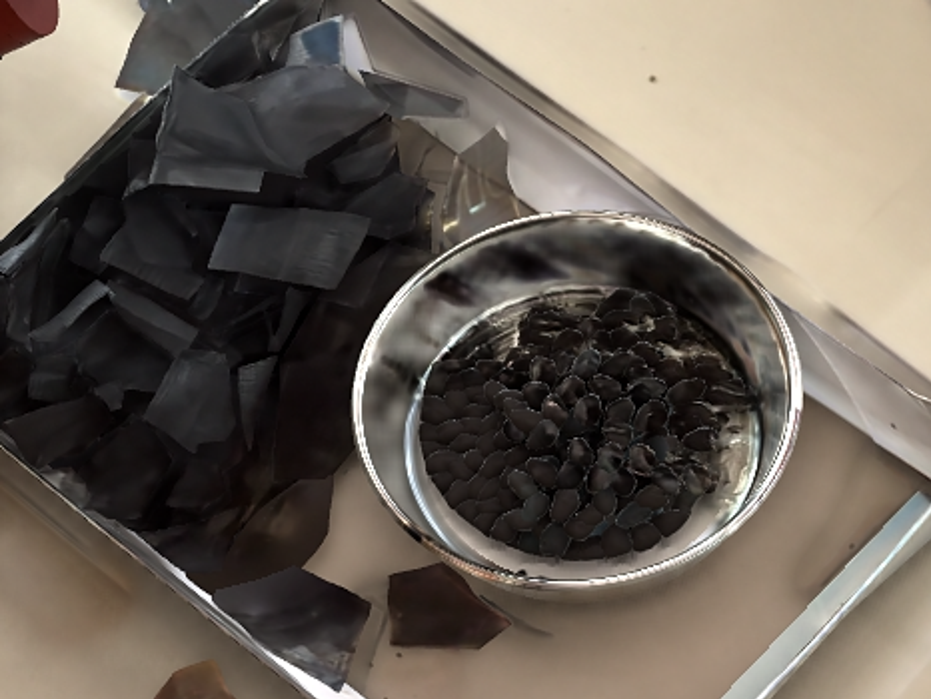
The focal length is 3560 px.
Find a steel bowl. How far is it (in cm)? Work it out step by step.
Pixel: (388, 392)
Opposite edges: (386, 305), (766, 495)
Size in pixels = √((766 − 386)² + (495 − 305)²) = 425 px
True size ≈ 21.2 cm
Depth = focal length × true size / size in pixels = 3560 × 21.2 / 425 = 177.6 cm
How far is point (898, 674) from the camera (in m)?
1.667
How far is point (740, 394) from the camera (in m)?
1.732
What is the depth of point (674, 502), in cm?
170.6
